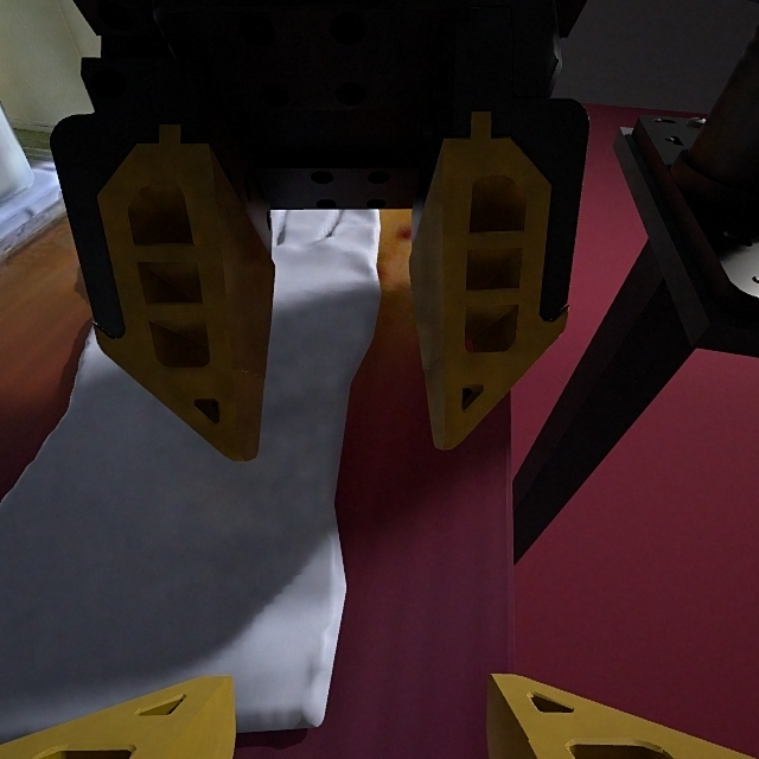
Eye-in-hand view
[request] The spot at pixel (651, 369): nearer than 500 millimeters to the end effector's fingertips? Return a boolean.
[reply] True
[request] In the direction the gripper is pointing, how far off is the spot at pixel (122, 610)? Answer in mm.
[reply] 29 millimeters.
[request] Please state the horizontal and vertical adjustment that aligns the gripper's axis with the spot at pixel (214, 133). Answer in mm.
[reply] 28 millimeters to the left and 99 millimeters up.
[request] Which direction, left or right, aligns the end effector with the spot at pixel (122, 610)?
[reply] Left.
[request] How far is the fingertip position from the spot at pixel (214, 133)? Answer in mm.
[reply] 105 millimeters.
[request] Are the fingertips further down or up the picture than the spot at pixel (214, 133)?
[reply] Down.
